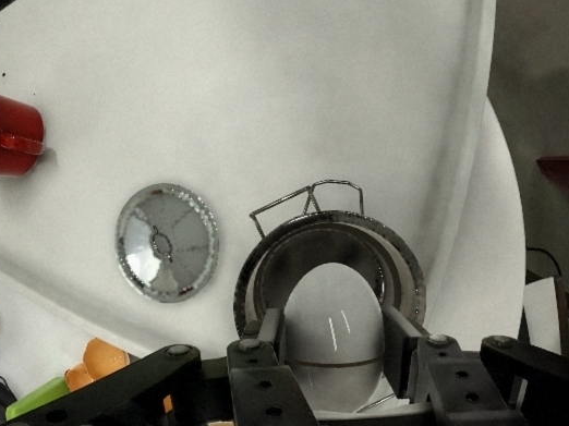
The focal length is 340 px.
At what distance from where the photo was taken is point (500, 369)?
0.071 meters

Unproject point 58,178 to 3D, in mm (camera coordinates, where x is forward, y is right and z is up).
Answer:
(290, -225, 38)

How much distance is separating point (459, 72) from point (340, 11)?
11.2cm

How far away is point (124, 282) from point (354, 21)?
0.302 m

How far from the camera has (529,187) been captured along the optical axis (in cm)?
90.5

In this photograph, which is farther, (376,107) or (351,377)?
(376,107)

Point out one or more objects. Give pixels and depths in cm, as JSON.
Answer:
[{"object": "silver pot lid", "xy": [165, 248], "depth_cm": 27.0}]

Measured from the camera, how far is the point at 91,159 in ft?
0.933

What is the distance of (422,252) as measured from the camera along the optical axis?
0.785ft

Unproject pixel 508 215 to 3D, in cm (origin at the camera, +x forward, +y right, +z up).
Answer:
(24.3, 18.6, 0.1)

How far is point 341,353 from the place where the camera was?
10.2cm

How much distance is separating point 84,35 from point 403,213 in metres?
0.361

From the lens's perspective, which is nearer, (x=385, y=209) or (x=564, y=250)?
(x=385, y=209)

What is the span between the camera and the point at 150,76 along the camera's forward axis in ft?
0.909

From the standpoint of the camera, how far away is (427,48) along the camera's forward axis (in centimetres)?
24.7

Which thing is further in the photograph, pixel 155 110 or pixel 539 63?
pixel 539 63

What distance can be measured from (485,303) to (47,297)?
0.397m

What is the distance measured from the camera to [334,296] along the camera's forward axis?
0.109 meters
